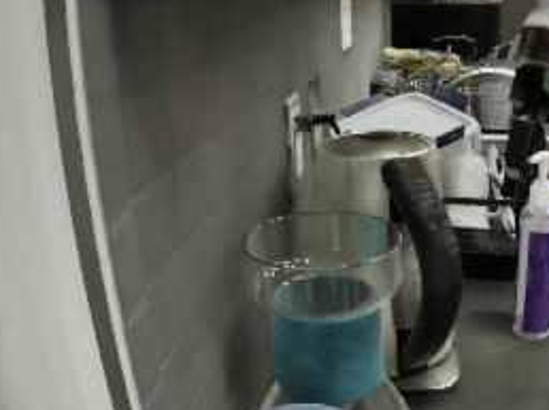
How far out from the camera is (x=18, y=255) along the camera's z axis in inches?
12.22

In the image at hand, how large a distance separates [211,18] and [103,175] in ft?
0.667

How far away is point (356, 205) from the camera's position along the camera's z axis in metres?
0.604

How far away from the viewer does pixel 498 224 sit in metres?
1.029

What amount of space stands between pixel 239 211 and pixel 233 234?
2.6cm

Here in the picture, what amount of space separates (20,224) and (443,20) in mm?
2460

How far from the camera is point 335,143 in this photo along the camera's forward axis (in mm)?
642

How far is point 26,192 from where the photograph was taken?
29.8cm

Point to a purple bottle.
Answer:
[535,313]

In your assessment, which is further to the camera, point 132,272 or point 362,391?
point 362,391

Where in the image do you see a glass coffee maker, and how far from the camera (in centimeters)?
(315,264), 53.1 centimeters

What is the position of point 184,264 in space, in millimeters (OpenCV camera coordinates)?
(-55, 36, 411)

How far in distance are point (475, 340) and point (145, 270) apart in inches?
19.16

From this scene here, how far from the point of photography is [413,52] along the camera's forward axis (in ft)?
7.100

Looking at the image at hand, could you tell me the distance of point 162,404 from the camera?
0.356 m

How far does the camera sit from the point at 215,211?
0.477 metres

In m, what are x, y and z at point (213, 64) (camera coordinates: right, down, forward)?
(-0.044, -0.098, 0.470)
